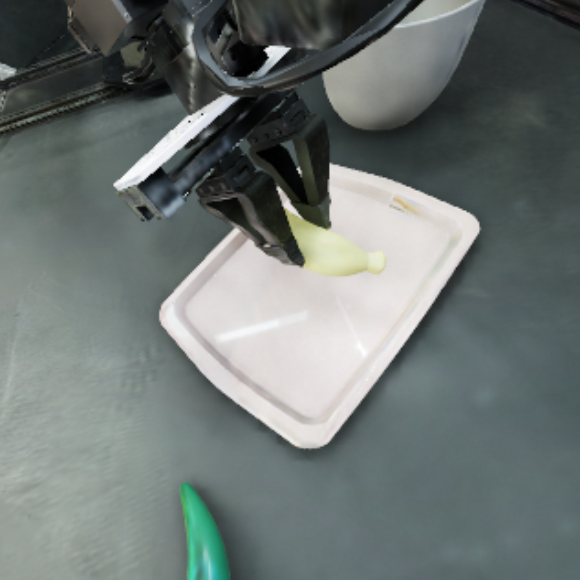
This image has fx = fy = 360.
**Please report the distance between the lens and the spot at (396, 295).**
I'd say 29.7 centimeters.

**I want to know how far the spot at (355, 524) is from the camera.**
About 23.0 centimeters.

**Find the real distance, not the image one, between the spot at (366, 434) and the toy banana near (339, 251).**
approx 11.1 centimeters

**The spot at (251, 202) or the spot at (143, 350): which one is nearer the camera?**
The spot at (251, 202).

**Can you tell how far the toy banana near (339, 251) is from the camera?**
I'd say 24.6 centimeters.

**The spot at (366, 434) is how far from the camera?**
It's roughly 25.2 centimeters from the lens.

